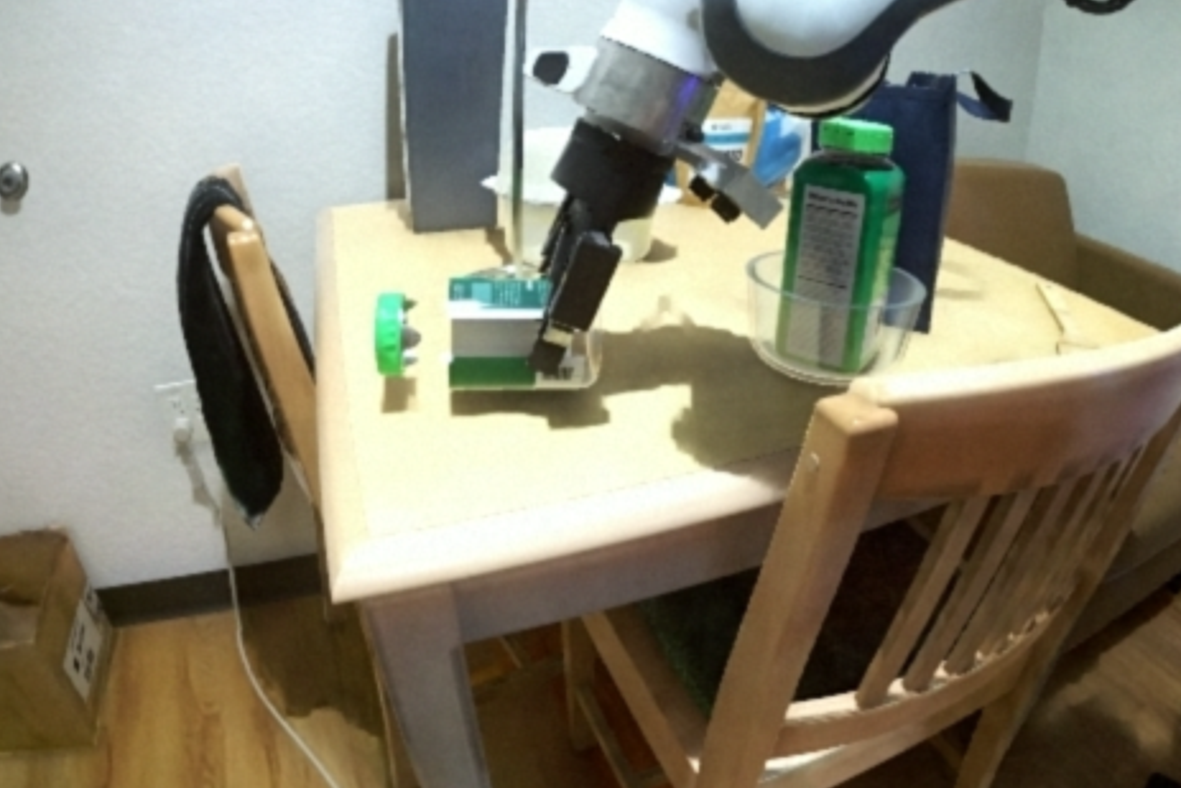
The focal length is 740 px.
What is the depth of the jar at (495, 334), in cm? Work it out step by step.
True size ≈ 13.8 cm
Edge pixels: (401, 334), (601, 334)
Size in the image = 601 - 401 = 200 px
Depth = focal length × true size / size in the image = 740 × 13.8 / 200 = 51.1 cm
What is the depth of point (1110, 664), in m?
1.25
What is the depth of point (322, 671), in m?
1.16
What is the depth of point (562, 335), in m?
0.47
